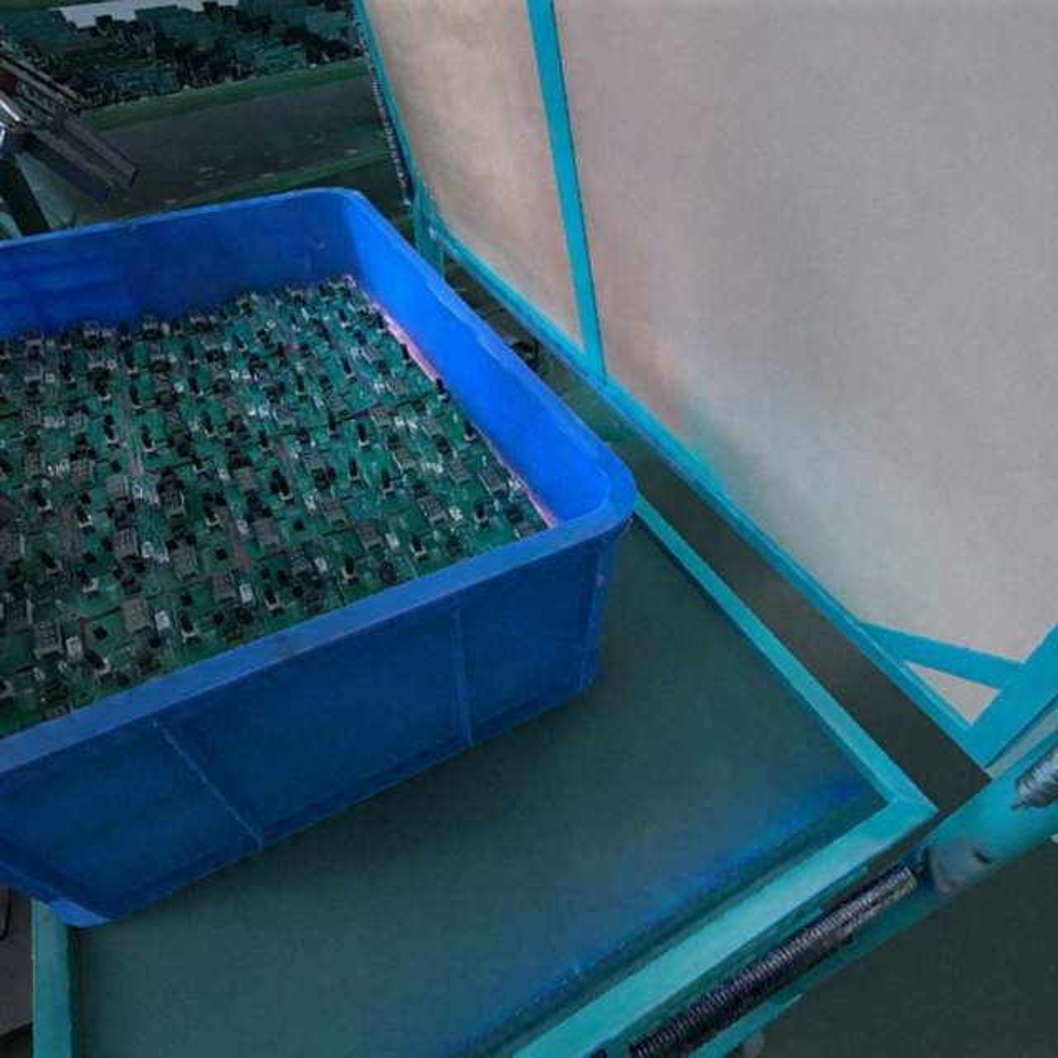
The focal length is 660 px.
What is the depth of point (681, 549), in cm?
61.8
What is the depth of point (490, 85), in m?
0.524
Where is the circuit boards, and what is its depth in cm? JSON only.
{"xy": [278, 53], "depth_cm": 96.5}
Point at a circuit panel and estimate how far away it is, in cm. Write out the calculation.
Location: (245, 491)
Edge pixels: (229, 505), (292, 483)
Size in pixels = √((292 − 229)² + (505 − 483)²) = 67 px
True size ≈ 5.0 cm
Depth = focal length × true size ÷ size in pixels = 660 × 5.0 ÷ 67 = 49.3 cm
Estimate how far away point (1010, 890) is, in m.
0.961
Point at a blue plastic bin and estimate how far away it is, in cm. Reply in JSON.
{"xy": [460, 650], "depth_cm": 39.1}
